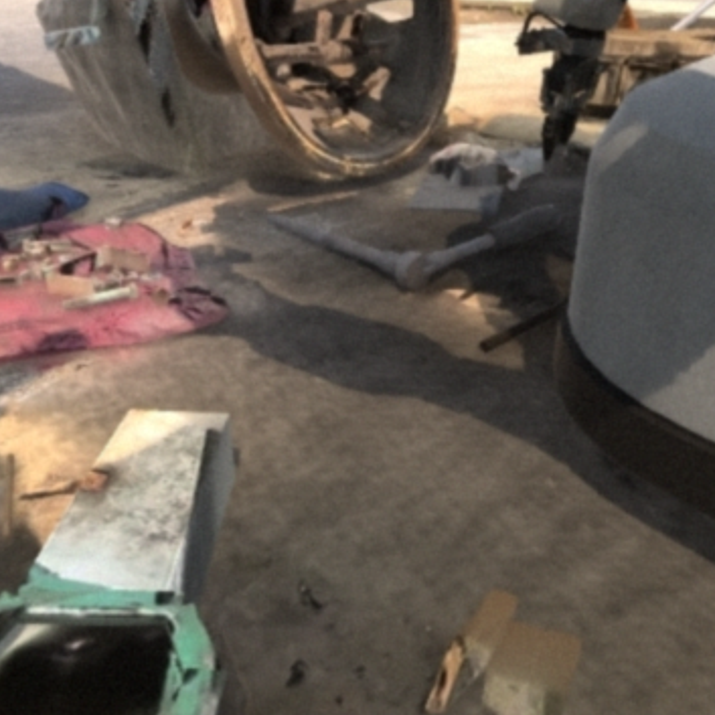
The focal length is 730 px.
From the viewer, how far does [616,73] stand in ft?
3.967

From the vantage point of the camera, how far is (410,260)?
29.96 inches

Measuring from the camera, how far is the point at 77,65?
1.172 metres

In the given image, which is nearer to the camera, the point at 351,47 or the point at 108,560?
the point at 108,560

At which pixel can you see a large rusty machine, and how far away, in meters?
(209,75), 1.065 meters

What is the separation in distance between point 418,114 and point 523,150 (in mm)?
183

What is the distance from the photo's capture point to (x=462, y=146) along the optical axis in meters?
1.111

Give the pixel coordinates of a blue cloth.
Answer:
[3, 207]

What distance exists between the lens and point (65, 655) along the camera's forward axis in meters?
0.327

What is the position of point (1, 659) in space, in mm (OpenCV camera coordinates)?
(-156, 131, 327)

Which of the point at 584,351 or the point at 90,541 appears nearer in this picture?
the point at 90,541

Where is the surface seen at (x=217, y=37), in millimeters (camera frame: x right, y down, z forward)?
(-181, -417, 933)

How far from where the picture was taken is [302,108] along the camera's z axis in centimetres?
109.5

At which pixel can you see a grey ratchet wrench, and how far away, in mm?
(531, 221), 877 mm

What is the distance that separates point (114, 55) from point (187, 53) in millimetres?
107

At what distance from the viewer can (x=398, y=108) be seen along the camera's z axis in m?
1.194

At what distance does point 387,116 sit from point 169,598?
99.3cm

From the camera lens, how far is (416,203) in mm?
1010

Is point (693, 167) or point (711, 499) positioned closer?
point (693, 167)

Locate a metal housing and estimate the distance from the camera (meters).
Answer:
[112, 691], 0.312 meters

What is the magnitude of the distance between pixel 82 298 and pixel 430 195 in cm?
52.9
